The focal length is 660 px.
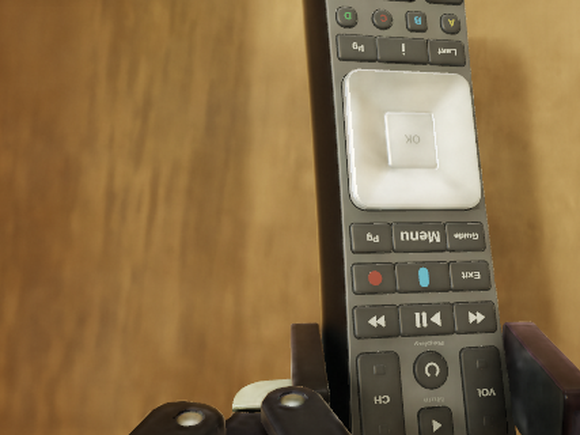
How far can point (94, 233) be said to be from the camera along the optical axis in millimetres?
250

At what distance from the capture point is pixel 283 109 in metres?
0.277

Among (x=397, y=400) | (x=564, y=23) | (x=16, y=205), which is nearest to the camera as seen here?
(x=397, y=400)

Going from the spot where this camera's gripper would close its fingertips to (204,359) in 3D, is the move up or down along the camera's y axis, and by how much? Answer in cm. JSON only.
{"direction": "down", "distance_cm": 2.1}

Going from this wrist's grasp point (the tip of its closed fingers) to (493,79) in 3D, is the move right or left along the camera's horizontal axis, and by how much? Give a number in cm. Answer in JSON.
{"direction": "right", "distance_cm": 6.4}

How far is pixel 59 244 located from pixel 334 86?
0.446 feet

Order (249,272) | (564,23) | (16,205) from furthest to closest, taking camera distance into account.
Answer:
(564,23) → (249,272) → (16,205)

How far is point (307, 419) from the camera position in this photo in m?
0.112

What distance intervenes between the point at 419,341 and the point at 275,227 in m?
0.123

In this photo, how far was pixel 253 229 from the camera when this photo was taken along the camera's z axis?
0.268 metres

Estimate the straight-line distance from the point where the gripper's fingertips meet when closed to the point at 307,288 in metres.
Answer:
0.106

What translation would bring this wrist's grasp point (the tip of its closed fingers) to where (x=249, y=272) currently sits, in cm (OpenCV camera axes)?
(-4.7, -1.3, 9.8)

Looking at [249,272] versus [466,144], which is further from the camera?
[249,272]

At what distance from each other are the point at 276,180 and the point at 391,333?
0.130m

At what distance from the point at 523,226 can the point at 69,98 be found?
0.204 meters

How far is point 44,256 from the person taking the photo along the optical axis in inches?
9.62

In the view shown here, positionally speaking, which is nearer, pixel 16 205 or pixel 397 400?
pixel 397 400

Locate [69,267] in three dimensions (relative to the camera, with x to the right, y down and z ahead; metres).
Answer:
(-0.083, 0.019, 0.247)

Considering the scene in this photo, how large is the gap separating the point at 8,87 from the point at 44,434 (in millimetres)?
130

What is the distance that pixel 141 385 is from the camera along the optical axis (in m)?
0.249

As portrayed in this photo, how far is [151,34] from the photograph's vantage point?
0.265m

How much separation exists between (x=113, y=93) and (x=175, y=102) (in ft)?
0.081

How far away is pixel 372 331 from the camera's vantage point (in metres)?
0.152

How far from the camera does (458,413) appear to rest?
154 mm

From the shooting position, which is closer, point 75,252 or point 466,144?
point 466,144

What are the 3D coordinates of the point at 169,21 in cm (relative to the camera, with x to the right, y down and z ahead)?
(-4.9, -8.0, 26.7)

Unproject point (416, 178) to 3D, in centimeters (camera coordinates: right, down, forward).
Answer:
(3.1, -0.9, 16.2)
